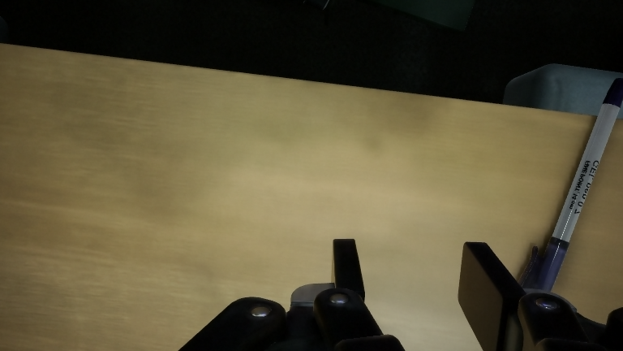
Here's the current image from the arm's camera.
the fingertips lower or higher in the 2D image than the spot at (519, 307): higher
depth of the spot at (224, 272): 277 millimeters
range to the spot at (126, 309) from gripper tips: 177 millimeters
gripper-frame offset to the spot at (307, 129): left: 33 millimeters, up: 23 millimeters and forward: 116 millimeters
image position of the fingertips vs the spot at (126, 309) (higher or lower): higher
